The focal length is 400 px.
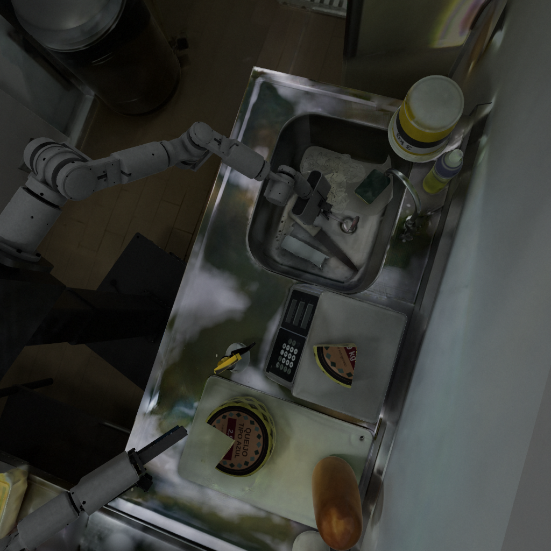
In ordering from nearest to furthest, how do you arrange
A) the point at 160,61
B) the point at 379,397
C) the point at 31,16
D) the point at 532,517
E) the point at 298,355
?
the point at 532,517 → the point at 379,397 → the point at 298,355 → the point at 31,16 → the point at 160,61

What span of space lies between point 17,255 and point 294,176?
0.718 metres

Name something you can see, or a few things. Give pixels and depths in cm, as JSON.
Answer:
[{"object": "dark cylindrical bin", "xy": [118, 55], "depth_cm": 173.5}, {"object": "white handled long knife", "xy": [338, 252], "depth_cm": 145.4}, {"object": "weighing scale platter", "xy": [349, 320], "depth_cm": 103.5}, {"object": "orange brown cylinder", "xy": [341, 531], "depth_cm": 88.2}]

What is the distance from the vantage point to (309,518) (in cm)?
113.8

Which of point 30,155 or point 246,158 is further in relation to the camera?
point 246,158

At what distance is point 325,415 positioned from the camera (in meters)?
1.169

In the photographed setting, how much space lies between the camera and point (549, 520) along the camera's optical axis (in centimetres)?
39.8

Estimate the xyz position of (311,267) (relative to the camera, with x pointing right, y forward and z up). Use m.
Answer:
(0.131, 1.470, 0.029)

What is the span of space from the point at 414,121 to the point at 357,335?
1.896 ft

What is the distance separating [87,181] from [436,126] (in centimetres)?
86.1

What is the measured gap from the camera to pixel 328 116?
127.0 cm

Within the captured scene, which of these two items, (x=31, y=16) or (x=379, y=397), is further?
(x=31, y=16)

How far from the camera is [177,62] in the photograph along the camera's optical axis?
7.351ft

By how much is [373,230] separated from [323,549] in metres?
0.998

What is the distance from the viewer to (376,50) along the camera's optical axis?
156.9 centimetres

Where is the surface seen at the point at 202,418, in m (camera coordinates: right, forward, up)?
(-0.220, 1.202, -0.429)

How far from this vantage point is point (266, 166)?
1.106m

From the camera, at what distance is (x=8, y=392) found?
6.132 feet
